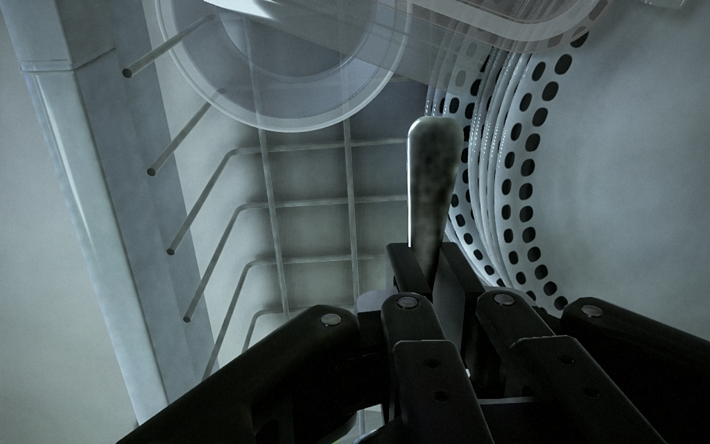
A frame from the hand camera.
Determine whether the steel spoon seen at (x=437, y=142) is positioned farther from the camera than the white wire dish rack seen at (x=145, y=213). no
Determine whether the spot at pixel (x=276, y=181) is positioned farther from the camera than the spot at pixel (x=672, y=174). yes
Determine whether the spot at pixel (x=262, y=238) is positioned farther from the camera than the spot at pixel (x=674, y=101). yes
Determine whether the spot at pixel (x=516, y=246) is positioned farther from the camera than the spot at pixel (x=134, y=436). yes
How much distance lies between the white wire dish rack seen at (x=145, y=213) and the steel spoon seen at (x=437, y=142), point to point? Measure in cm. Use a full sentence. The estimated distance from the steel spoon seen at (x=437, y=142) to the white wire dish rack seen at (x=145, y=213) is 10.3 cm.
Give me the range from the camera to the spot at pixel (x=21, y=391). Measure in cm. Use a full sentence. The spot at pixel (x=21, y=391) is at a depth of 38.7 cm.
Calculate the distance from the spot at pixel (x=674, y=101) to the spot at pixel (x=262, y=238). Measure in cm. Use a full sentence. The spot at pixel (x=262, y=238) lies at a distance from the spot at pixel (x=674, y=101) of about 22.1 cm.
